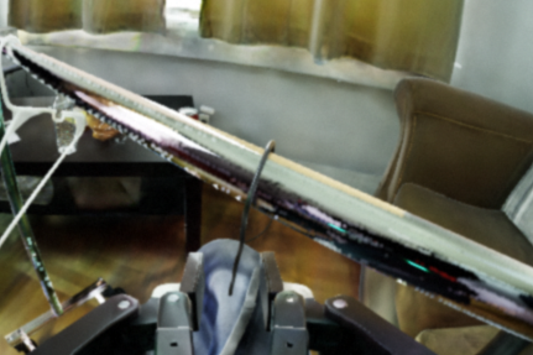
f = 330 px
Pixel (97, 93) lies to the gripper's left.
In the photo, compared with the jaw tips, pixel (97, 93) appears higher.
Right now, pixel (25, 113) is 38 centimeters from the gripper tips.
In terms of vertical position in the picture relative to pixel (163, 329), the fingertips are further up.
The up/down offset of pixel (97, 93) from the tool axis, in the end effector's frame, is 9 centimeters up.
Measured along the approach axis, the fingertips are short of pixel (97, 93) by 5 centimeters.
